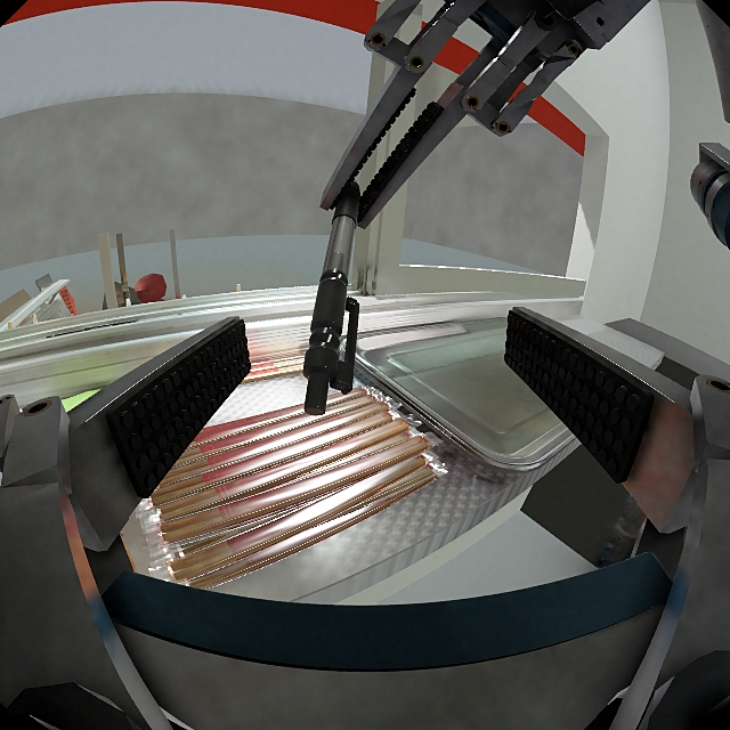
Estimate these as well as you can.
**Question:** Work out which of the chopstick packet at x=300, y=434 and the pen at x=322, y=325 is closer to the camera.
**Answer:** the pen

**Question:** distance from camera to the point at x=280, y=343? No need to be exact.
**Answer:** approximately 0.41 m

**Question:** What is the distance between the camera and the point at x=622, y=576? No need to be exact.
**Answer:** approximately 0.02 m

**Question:** what depth is the point at x=306, y=357 at
No need to be exact.
**Answer:** approximately 0.11 m

**Question:** Depth to the point at x=544, y=30, please. No need to be exact.
**Answer:** approximately 0.08 m

**Question:** Is the point at x=343, y=211 nearer to the point the photo was taken from than the point at x=362, y=308? Write 1 for yes and 0 for no.
**Answer:** 1

